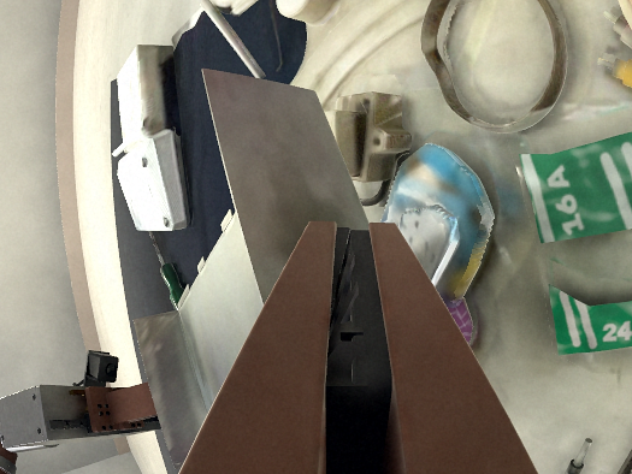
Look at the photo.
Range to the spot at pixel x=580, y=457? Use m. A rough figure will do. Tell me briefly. Roughly 0.14 meters.
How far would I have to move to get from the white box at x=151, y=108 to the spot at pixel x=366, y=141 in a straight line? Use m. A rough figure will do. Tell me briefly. Best guess: 0.43 meters.
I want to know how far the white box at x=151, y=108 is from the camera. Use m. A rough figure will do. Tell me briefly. Approximately 0.52 meters.
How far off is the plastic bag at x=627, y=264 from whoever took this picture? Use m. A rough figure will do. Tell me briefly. 0.13 meters from the camera.
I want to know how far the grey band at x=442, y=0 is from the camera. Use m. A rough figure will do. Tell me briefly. 0.16 meters from the camera.
